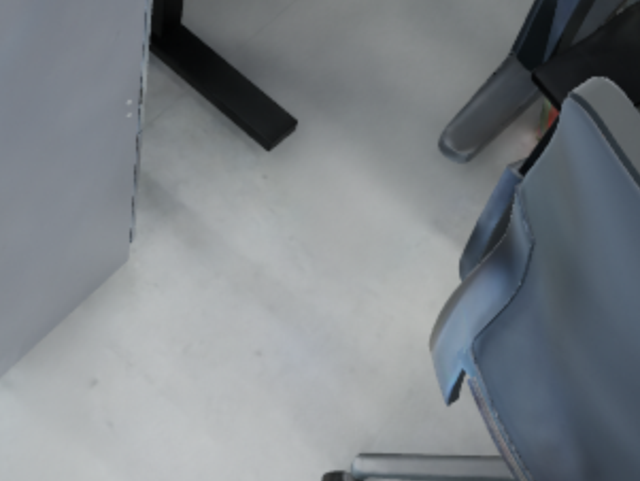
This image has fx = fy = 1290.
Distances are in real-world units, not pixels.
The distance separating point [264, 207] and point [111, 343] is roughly 0.34 m.
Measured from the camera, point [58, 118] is 1.46 m away.
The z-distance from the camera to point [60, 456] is 1.81 m.
